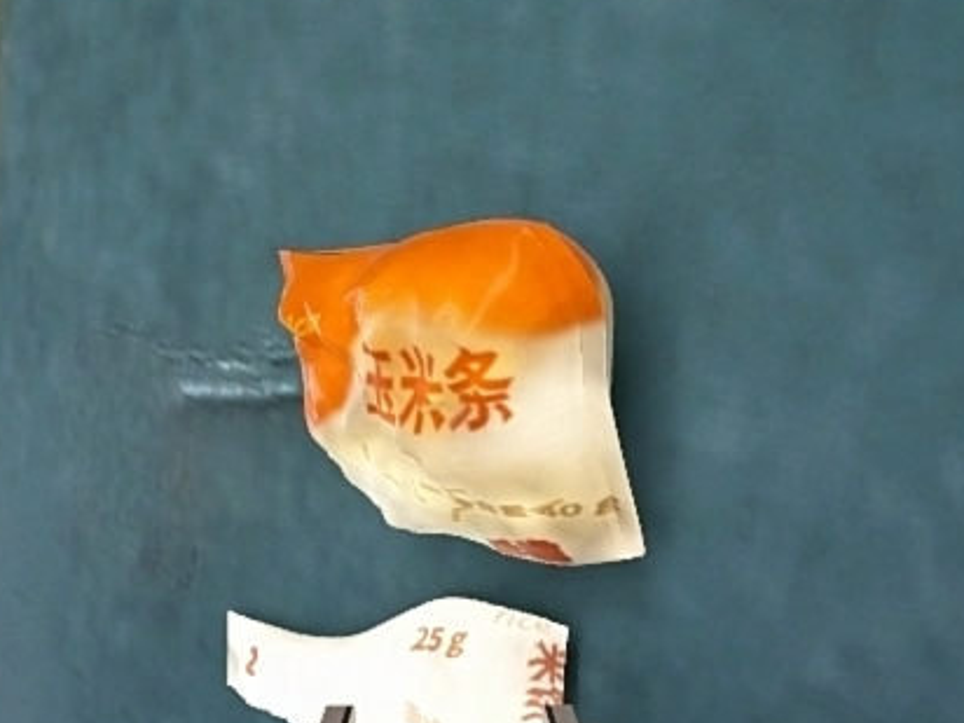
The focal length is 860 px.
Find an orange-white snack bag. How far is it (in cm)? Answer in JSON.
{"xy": [457, 359], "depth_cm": 19.5}
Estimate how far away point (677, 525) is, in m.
0.238
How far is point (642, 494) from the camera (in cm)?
24.4
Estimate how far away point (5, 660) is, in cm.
45.3
